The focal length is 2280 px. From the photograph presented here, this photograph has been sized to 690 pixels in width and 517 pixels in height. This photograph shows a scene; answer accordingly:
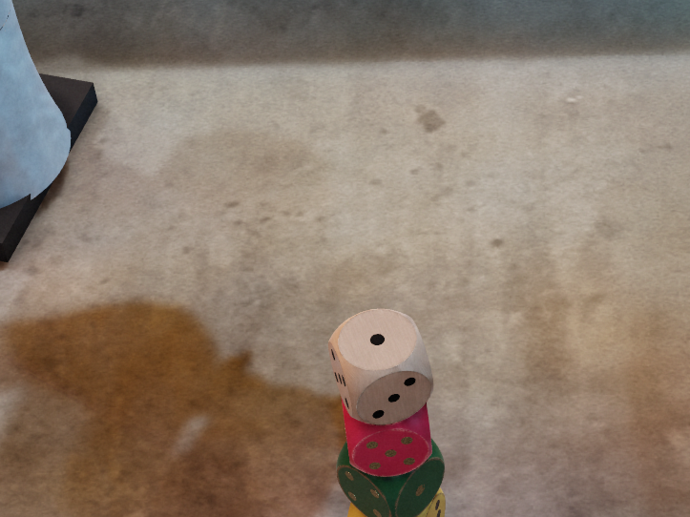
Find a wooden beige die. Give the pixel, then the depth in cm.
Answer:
(375, 352), 130.3 cm

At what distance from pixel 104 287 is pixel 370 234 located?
0.194 m

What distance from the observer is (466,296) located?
158.7 cm

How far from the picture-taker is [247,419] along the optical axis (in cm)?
153.2

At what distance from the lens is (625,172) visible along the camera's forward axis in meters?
1.652

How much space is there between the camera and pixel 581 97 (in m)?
1.707

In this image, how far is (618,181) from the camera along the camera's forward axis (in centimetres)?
164.6

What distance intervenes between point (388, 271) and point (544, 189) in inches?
5.27

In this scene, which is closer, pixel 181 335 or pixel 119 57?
pixel 181 335

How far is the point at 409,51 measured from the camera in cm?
175.8

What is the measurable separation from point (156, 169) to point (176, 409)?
0.758 feet

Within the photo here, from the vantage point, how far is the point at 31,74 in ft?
5.390

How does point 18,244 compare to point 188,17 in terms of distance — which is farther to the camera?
point 188,17

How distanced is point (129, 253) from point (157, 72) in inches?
7.41

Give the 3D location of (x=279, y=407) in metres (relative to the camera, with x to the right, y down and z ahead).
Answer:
(-0.044, 0.101, 1.536)

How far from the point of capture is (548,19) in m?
1.768

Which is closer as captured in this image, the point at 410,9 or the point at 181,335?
the point at 181,335

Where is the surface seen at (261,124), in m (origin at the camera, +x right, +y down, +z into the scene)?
(-0.063, -0.101, 1.720)
